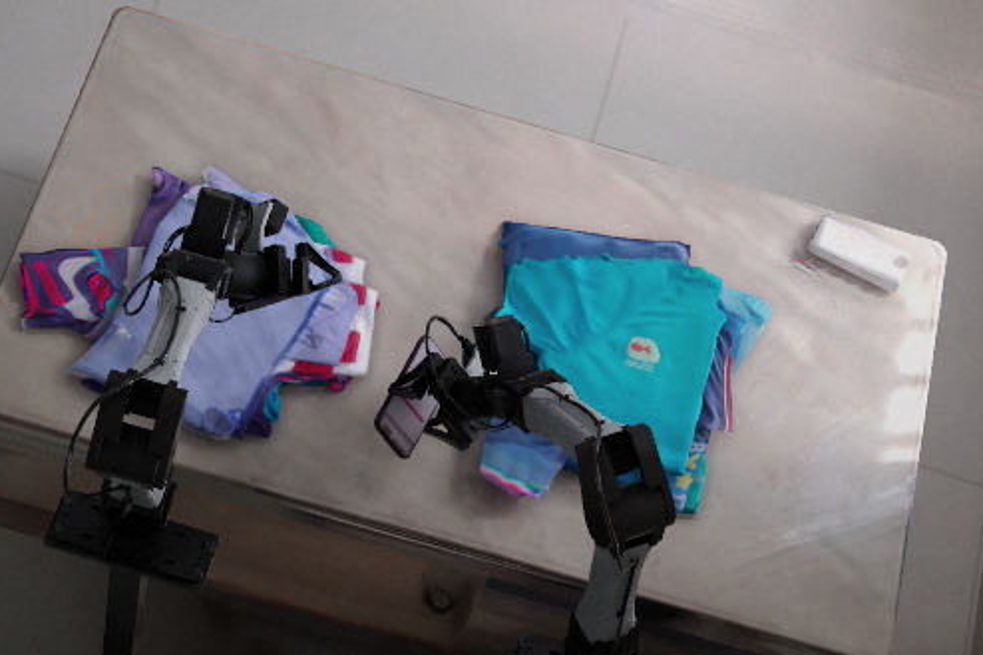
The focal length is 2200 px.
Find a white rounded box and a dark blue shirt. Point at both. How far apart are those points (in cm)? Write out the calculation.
White rounded box: pixel (848, 243), depth ≈ 330.0 cm
Dark blue shirt: pixel (574, 245), depth ≈ 319.5 cm
Difference across the image ≈ 41.3 cm
Depth difference = 330.0 - 319.5 = 10.5 cm
Distance = √(difference across the image² + depth difference²) = √(41.3² + 10.5²) = 42.6 cm
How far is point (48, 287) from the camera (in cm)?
299.8
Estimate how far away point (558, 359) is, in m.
3.062
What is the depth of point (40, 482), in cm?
313.3
